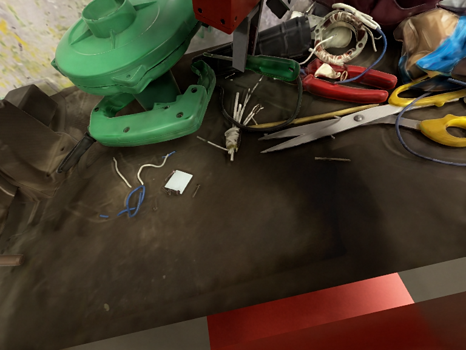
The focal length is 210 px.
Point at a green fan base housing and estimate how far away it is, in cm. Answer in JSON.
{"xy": [153, 96], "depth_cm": 33.9}
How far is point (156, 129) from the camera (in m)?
0.286
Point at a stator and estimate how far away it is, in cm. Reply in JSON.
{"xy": [327, 33], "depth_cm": 35.8}
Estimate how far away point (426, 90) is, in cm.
28.7
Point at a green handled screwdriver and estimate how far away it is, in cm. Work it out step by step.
Position in the image: (261, 64)
Edge pixels: (246, 62), (299, 72)
Span in pixels = √((299 − 246)² + (72 − 62)²) = 54 px
True span ≈ 8.2 cm
Distance from the camera = focal length × true span / span in pixels = 210 × 8.2 / 54 = 31.9 cm
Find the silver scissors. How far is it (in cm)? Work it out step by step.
Position in the image: (380, 116)
Edge pixels: (276, 150), (416, 98)
Span in pixels = √((416 − 276)² + (150 − 98)²) = 149 px
True span ≈ 20.0 cm
Distance from the camera = focal length × true span / span in pixels = 210 × 20.0 / 149 = 28.2 cm
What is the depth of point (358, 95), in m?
0.310
